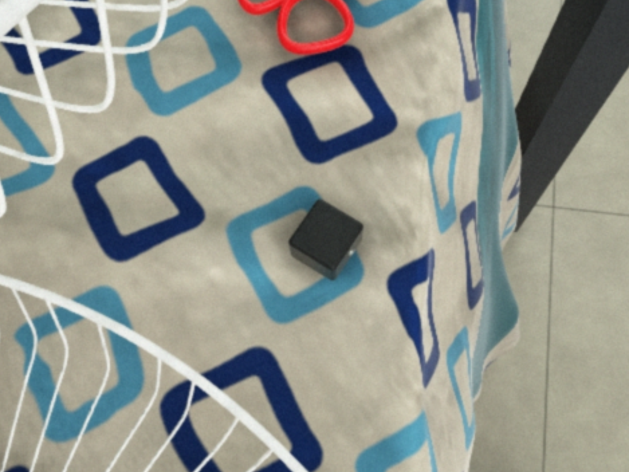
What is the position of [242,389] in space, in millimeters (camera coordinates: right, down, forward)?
(-27, 57, 277)

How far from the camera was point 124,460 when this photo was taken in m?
0.273

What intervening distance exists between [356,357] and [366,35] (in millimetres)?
140

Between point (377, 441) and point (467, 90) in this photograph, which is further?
point (467, 90)

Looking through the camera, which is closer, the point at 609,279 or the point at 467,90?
the point at 467,90

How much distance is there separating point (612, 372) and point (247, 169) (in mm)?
868

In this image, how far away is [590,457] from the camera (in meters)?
0.987

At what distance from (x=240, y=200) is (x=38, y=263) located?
0.269ft

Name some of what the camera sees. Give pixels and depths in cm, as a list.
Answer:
- small black box (323, 250): 27.4 cm
- red handled scissors (291, 46): 31.1 cm

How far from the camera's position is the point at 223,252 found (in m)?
0.288

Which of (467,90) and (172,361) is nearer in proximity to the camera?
(172,361)

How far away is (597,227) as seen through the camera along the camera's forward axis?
110.0 centimetres

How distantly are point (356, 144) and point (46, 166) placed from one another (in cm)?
12.9

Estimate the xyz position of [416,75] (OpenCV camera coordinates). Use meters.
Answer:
(0.044, -0.069, 0.319)

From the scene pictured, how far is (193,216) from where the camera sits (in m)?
0.294

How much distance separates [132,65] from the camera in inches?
12.68

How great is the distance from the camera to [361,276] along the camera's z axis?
0.945ft

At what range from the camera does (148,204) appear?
0.298 m
